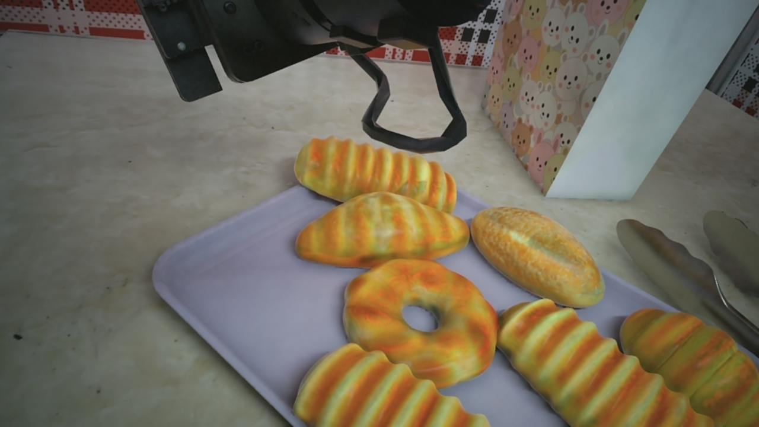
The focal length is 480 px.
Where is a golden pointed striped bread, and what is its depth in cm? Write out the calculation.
Pixel: (361, 223)
Opposite edges: (295, 241), (460, 218)
Size in pixels = √((460 - 295)² + (241 - 218)²) = 167 px
Real size ≈ 13.6 cm
Distance from the camera = focal length · real size / size in pixels = 480 · 13.6 / 167 = 39.1 cm
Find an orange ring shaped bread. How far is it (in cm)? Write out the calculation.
Pixel: (405, 286)
Opposite edges: (351, 279), (493, 356)
Size in pixels = √((493 - 351)² + (356 - 279)²) = 162 px
Real size ≈ 10.6 cm
Distance from the camera = focal length · real size / size in pixels = 480 · 10.6 / 162 = 31.4 cm
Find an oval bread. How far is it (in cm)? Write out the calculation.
Pixel: (545, 264)
Opposite edges: (476, 214), (603, 295)
Size in pixels = √((603 - 476)² + (295 - 214)²) = 151 px
Real size ≈ 11.5 cm
Distance from the camera = focal length · real size / size in pixels = 480 · 11.5 / 151 = 36.6 cm
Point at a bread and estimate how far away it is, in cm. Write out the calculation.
Pixel: (602, 375)
Opposite edges: (566, 422), (621, 352)
Size in pixels = √((621 - 566)² + (422 - 352)²) = 89 px
Real size ≈ 5.5 cm
Distance from the camera = focal length · real size / size in pixels = 480 · 5.5 / 89 = 29.7 cm
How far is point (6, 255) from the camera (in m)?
0.329
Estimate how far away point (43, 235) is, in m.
0.349
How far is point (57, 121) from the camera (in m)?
0.463
